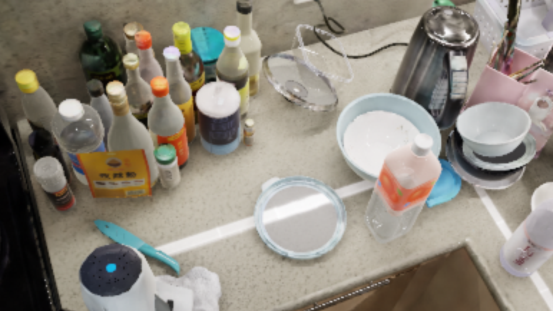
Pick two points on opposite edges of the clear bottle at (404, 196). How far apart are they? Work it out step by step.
True size ≈ 10.0 cm
Endpoints: (376, 182), (422, 205)
Size in the image = √((422 - 376)² + (205 - 182)²) = 51 px
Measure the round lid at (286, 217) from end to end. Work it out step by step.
True size ≈ 18.9 cm
Endpoints: (253, 217), (346, 217)
Size in the image = 346 - 253 = 93 px
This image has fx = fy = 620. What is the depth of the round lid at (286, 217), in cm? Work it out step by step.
Distance from the camera = focal length × true size / size in the image = 620 × 18.9 / 93 = 126.0 cm
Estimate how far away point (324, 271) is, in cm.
122.1
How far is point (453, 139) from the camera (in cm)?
132.5
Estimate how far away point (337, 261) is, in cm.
123.5
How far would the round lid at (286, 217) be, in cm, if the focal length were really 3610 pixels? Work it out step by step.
Distance from the camera = focal length × true size / size in the image = 3610 × 18.9 / 93 = 733.6 cm
